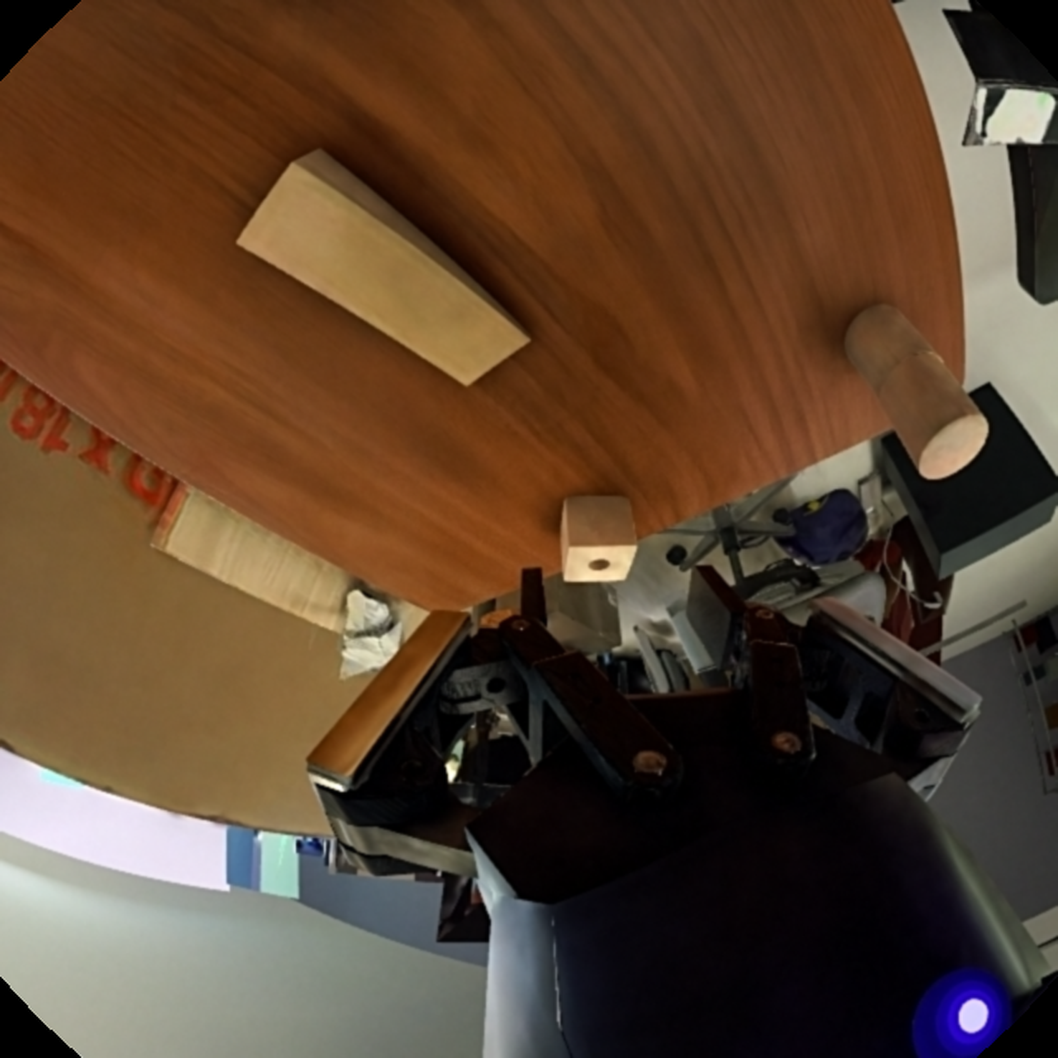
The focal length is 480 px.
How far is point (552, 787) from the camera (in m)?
0.07
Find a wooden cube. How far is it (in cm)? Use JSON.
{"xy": [592, 539], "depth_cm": 20.0}
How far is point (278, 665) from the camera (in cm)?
24.7
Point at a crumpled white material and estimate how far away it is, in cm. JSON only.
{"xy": [381, 640], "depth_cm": 30.0}
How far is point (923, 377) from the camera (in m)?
0.10
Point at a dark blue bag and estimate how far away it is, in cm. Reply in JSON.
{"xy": [825, 526], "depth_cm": 135.0}
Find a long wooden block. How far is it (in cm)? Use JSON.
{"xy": [458, 323], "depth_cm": 13.5}
